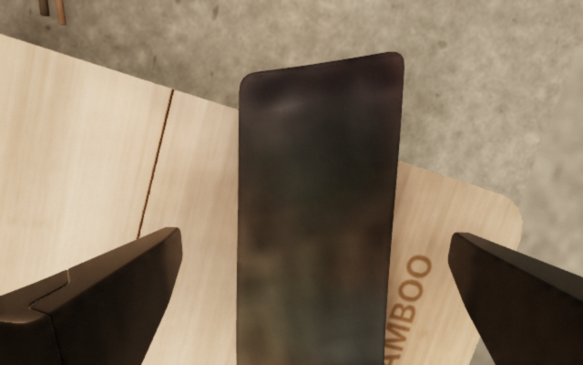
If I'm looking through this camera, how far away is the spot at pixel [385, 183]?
11.3cm.
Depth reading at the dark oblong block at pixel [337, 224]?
11.5cm.
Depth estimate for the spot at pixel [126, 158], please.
13.7cm.
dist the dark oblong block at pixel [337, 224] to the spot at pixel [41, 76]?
11.7cm.
